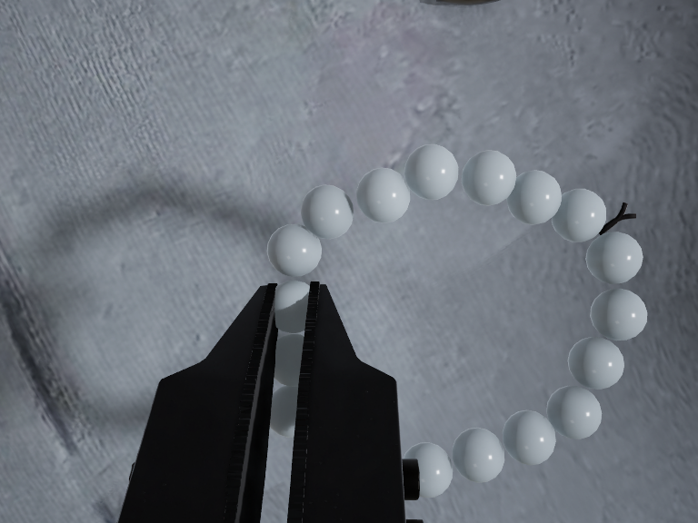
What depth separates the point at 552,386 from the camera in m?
0.208

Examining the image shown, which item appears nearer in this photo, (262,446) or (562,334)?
(262,446)

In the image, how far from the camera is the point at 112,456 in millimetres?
209

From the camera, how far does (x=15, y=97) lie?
0.202 m

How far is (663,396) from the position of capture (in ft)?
0.691

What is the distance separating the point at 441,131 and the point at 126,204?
86mm

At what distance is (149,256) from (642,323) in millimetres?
127

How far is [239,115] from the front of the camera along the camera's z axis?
20.0 centimetres

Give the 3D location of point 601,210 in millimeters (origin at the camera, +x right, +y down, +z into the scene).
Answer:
(44, -9, 132)

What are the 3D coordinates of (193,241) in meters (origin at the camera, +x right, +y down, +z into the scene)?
(-0.042, -0.005, 0.202)

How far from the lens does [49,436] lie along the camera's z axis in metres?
0.209

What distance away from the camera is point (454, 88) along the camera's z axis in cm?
20.0

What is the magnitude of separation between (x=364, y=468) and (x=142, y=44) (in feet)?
0.484

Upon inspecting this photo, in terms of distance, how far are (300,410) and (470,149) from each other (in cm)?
12.0

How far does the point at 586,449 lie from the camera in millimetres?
212

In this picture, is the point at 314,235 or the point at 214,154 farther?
the point at 214,154

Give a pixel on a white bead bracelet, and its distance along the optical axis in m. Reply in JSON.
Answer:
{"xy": [570, 222], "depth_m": 0.132}

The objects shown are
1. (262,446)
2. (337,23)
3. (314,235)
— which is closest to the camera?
(262,446)
